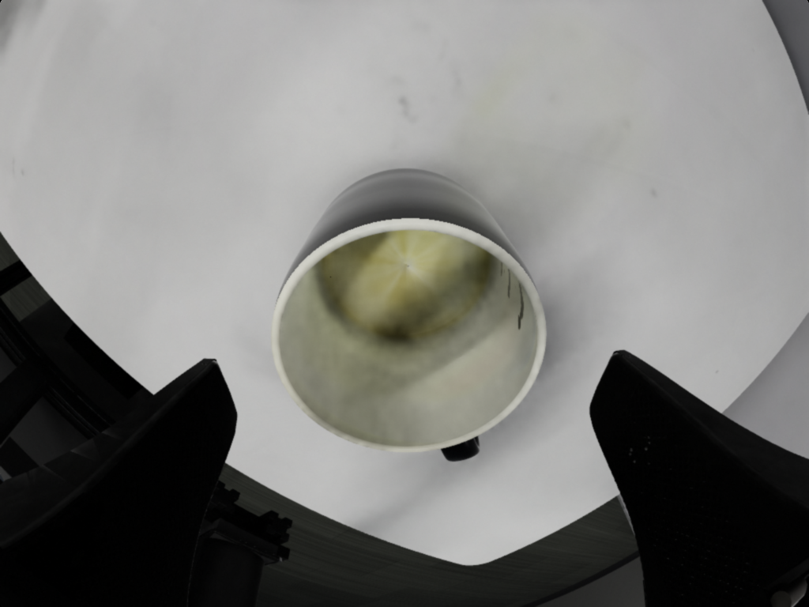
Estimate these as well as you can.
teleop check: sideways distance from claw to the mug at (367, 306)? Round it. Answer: 2 centimetres to the left
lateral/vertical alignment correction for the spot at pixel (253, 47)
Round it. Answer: 8 centimetres to the left, 11 centimetres up
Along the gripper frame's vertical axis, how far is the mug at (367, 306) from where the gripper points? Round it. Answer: 3 centimetres down
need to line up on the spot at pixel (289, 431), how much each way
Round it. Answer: 9 centimetres to the left, 14 centimetres down
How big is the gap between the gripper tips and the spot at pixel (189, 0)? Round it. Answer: 22 centimetres
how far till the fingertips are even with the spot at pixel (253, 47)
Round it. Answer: 11 centimetres
